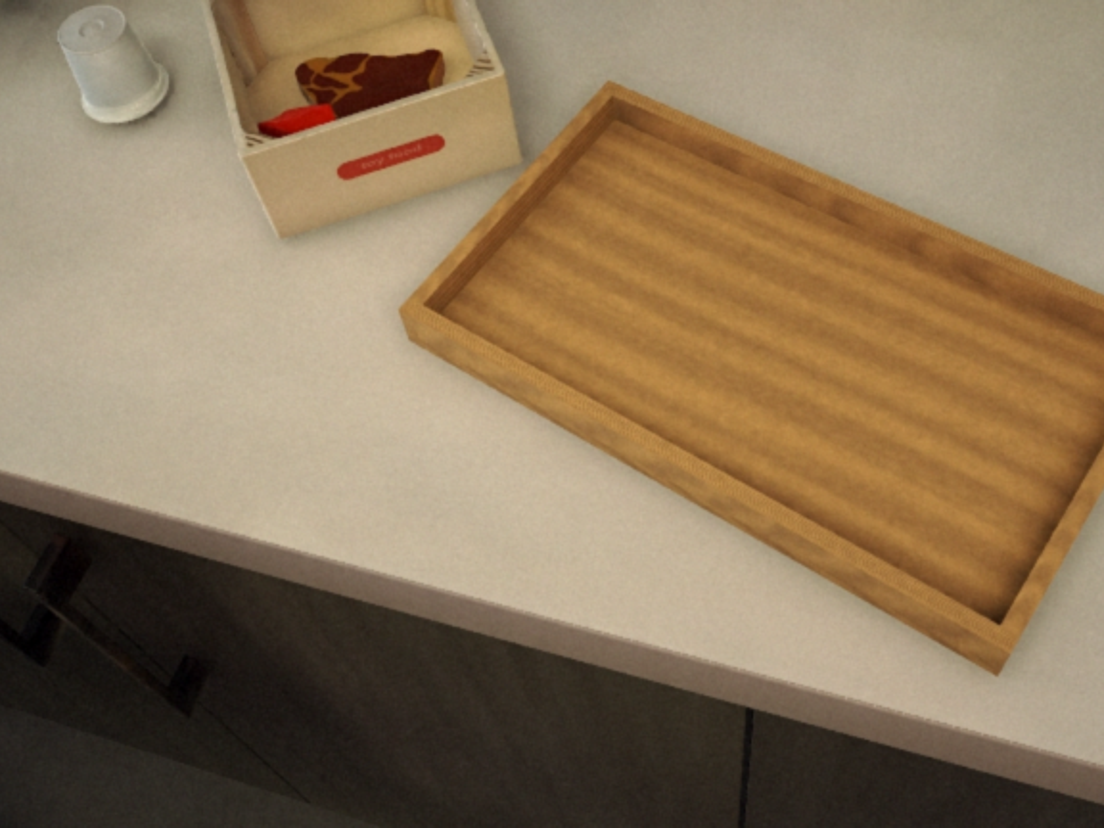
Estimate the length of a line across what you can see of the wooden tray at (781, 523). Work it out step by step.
Actual size ≈ 29.8 cm
Edge pixels: (398, 308), (1011, 653)
Size in pixels = √((1011 - 398)² + (653 - 308)²) = 703 px
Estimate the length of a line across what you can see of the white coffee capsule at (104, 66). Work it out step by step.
Actual size ≈ 4.0 cm
Edge pixels: (78, 84), (141, 42)
Size in pixels = √((141 - 78)² + (84 - 42)²) = 76 px
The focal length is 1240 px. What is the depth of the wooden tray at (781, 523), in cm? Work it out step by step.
Distance = focal length · actual size / size in pixels = 1240 · 29.8 / 703 = 52.6 cm
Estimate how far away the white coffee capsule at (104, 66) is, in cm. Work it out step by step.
Distance = focal length · actual size / size in pixels = 1240 · 4.0 / 76 = 65.3 cm
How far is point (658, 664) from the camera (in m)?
0.513
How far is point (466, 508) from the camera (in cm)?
54.1
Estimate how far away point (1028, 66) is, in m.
0.644
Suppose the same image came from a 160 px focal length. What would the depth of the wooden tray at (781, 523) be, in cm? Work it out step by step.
Distance = focal length · actual size / size in pixels = 160 · 29.8 / 703 = 6.8 cm
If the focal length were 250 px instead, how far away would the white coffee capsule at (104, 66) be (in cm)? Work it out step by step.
Distance = focal length · actual size / size in pixels = 250 · 4.0 / 76 = 13.2 cm
